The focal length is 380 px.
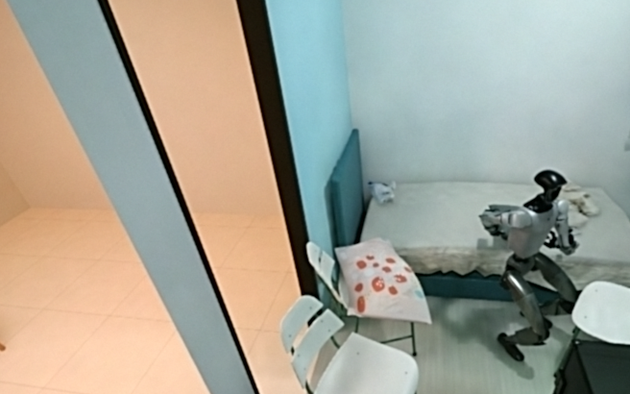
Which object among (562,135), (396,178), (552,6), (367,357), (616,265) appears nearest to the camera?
(367,357)

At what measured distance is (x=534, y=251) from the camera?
192.4 centimetres

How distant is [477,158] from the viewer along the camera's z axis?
3026mm

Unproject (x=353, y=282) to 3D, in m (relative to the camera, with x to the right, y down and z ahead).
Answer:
(0.225, 0.489, 2.120)

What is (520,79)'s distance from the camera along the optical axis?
2.67m

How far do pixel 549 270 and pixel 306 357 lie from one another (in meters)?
1.43

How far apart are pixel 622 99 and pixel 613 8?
60.1 centimetres

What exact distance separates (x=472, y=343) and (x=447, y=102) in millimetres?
1743

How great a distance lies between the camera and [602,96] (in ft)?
8.44

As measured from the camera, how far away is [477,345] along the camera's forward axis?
2198 millimetres

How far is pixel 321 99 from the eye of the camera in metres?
2.33

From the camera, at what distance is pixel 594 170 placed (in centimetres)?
281.4

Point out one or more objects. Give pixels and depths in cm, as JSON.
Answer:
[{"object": "pink patterned pillow", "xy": [402, 299], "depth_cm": 193.8}, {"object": "chair", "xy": [327, 277], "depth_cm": 209.7}]

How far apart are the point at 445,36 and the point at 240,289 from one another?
7.729 ft

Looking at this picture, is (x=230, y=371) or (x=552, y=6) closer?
(x=230, y=371)

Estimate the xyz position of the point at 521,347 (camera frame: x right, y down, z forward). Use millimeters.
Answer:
(1255, 914, 2136)

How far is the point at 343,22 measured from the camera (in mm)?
2835

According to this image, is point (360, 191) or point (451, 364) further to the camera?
point (360, 191)
